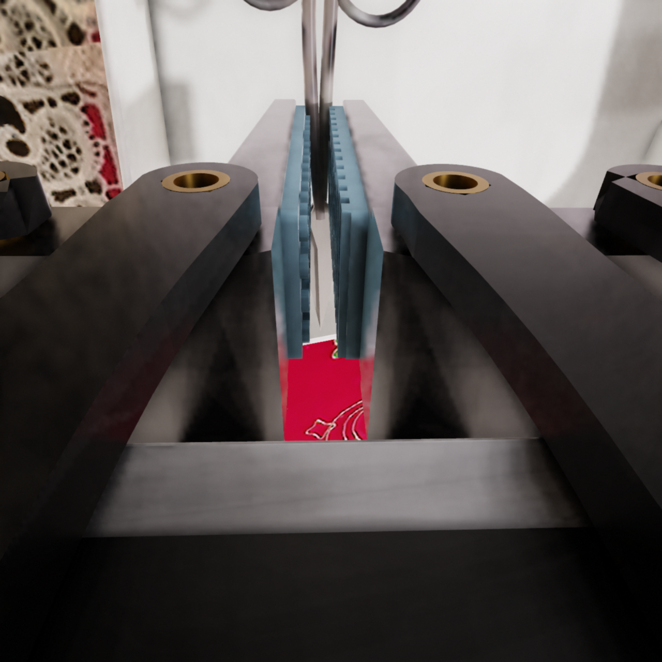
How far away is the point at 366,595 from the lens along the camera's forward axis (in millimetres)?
18

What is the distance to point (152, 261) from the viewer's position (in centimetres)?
3.0

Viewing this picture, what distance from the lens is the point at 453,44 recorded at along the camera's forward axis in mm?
145

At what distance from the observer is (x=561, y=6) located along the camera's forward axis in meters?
0.145

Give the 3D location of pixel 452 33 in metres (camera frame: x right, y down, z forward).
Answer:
(0.037, -0.090, 0.143)

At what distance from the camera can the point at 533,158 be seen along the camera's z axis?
17.7 cm

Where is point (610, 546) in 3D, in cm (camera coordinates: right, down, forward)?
(1.1, 0.9, 1.9)

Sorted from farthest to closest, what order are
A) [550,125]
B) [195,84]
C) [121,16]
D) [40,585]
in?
[550,125] → [195,84] → [121,16] → [40,585]

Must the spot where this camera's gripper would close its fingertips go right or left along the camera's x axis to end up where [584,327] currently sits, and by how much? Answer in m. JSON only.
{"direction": "right", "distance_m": 0.016}

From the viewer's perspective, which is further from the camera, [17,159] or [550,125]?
[550,125]

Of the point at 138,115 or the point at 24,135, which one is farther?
the point at 24,135

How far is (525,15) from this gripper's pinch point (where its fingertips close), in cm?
9.4

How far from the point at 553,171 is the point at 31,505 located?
20.4cm

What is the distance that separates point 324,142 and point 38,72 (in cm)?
8.6

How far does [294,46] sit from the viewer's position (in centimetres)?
13.5

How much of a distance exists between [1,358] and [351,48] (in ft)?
0.477

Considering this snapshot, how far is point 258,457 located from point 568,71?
185 millimetres

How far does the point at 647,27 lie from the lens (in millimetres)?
156

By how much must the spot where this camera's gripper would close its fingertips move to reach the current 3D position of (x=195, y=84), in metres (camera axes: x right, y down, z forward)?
(-0.036, -0.032, 0.029)

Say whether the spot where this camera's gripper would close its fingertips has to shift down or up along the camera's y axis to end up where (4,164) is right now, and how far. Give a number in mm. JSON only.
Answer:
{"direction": "down", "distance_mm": 22}

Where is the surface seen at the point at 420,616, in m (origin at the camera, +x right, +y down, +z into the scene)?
(0.003, 0.011, 0.018)

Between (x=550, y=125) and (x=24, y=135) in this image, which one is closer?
(x=24, y=135)

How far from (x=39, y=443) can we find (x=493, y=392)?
0.044m

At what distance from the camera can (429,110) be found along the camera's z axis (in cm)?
15.6

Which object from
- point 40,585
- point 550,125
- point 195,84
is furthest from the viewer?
point 550,125

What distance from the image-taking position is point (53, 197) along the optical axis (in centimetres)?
14.9

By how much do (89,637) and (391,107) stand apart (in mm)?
161
